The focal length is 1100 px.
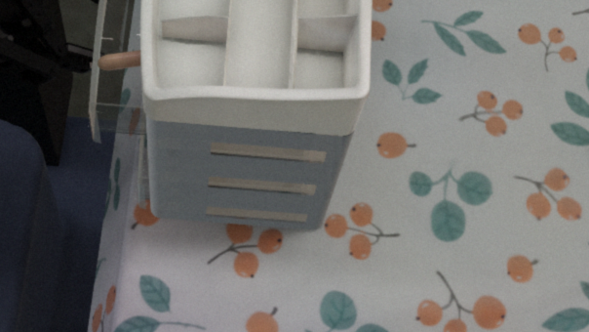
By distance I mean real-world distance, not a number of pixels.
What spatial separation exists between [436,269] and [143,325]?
0.836 ft

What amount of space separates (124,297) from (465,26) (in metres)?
0.415

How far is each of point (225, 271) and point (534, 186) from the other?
0.956ft

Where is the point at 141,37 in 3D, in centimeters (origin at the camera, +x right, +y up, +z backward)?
(-10.6, 8.9, -76.9)

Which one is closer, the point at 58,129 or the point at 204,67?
the point at 204,67

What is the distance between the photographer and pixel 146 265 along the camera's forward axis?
935 mm

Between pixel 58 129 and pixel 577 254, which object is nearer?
pixel 577 254

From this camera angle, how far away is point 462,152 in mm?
1004

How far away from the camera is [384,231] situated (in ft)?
3.169

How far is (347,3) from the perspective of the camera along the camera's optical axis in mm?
811

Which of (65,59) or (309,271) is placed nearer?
(65,59)

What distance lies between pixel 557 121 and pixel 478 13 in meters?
0.133

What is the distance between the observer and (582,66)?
3.456 feet

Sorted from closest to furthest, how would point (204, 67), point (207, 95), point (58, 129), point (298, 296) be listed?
point (207, 95)
point (204, 67)
point (298, 296)
point (58, 129)

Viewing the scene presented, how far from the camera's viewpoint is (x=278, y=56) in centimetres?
80.0

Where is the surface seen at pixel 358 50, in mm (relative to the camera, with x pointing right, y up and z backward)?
(43, 78, -745)

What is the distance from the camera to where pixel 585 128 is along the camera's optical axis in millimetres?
1026

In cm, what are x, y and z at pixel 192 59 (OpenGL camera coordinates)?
(-7.3, 7.7, -79.3)

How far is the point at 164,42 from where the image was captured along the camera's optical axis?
79.7 cm

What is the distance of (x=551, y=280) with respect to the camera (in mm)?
961

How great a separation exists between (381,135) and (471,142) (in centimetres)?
8.3

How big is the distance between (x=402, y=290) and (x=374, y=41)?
0.246 m

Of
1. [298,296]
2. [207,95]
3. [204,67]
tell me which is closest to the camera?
[207,95]
